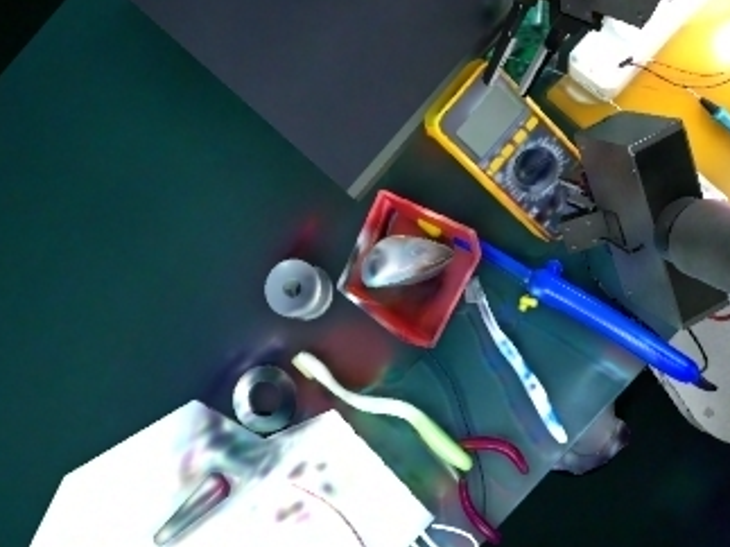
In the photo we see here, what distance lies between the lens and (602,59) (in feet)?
2.30

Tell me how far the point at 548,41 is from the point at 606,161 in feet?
0.47

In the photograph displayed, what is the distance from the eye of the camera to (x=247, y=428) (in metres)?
0.79

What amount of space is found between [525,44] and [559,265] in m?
0.24

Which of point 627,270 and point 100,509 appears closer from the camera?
point 627,270

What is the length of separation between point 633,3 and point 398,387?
1.398 feet

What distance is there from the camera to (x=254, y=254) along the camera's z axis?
32.16 inches

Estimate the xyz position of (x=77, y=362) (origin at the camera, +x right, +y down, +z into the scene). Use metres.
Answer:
(-0.328, 0.102, 0.859)

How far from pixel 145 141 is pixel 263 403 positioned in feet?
1.13

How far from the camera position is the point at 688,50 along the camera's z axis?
71.3cm

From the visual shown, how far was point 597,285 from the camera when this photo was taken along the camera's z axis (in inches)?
28.02

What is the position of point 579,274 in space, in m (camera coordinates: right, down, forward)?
(0.219, 0.001, 0.718)

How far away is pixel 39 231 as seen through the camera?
2.942ft

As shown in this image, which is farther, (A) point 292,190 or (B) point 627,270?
(A) point 292,190

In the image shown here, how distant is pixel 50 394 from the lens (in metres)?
0.86

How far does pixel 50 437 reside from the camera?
2.809 ft
